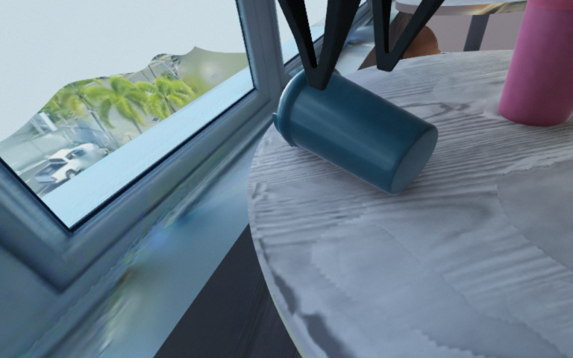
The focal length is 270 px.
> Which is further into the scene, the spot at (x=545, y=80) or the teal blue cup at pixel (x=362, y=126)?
spot at (x=545, y=80)
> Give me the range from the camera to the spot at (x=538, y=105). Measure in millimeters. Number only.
265
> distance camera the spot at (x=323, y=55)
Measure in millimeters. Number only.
174
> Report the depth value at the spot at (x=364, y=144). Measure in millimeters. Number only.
204
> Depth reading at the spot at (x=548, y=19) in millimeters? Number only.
228
